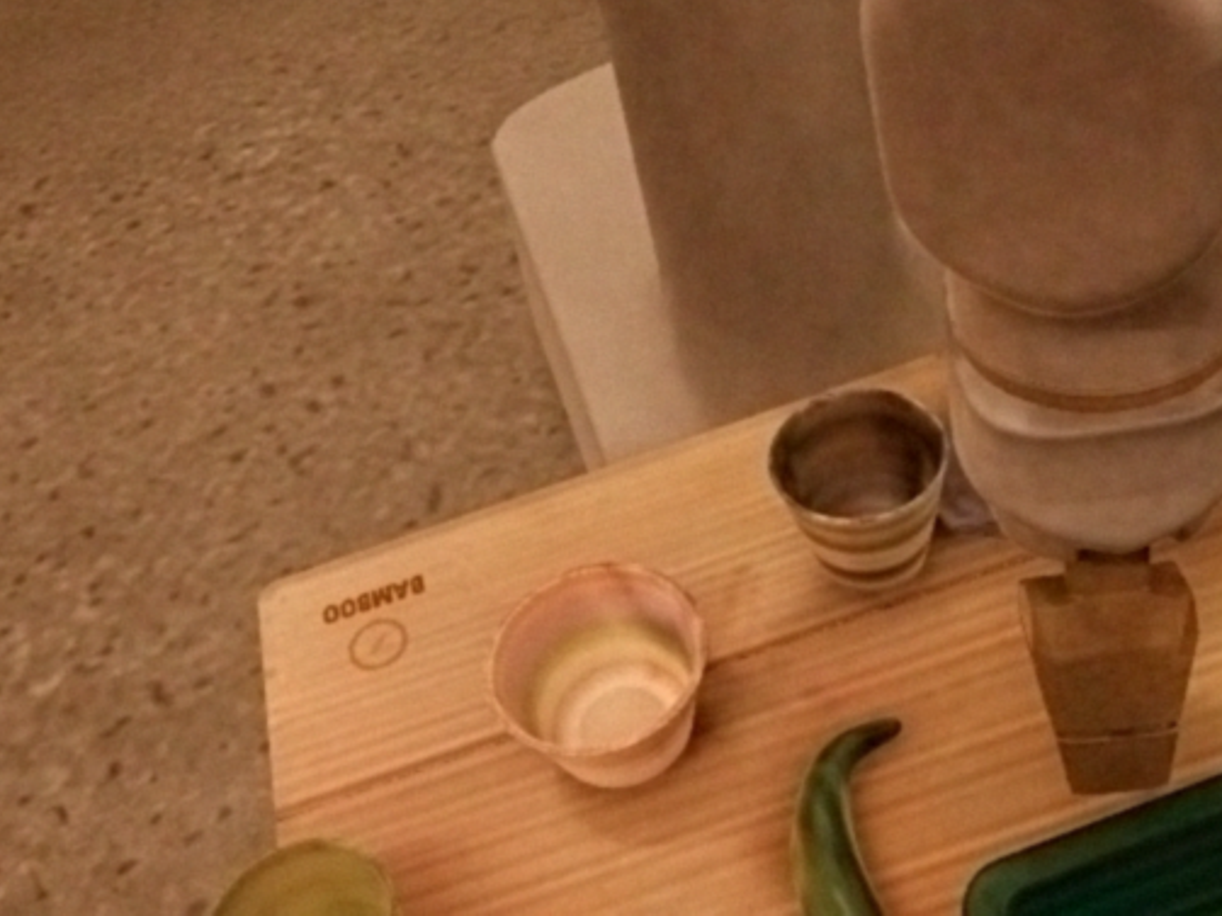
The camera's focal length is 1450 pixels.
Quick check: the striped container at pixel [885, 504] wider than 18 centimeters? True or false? False.
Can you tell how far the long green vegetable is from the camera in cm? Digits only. 55.7
